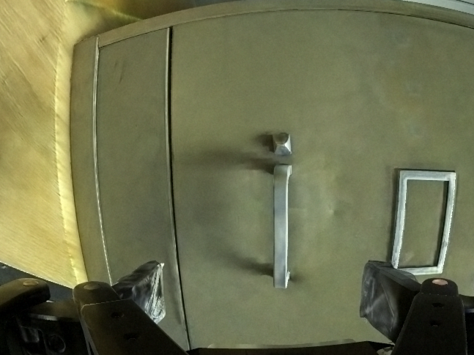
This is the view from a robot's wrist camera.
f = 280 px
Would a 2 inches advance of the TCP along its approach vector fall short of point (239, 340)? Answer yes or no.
yes
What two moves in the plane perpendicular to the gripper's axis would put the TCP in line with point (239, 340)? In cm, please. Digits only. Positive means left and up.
[1.4, -10.2]
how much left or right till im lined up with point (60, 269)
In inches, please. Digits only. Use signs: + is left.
7.9
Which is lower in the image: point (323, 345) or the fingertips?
point (323, 345)
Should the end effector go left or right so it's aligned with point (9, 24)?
left
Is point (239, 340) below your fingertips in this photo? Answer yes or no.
yes
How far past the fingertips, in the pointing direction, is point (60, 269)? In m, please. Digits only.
0.110
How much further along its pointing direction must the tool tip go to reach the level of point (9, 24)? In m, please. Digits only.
0.020
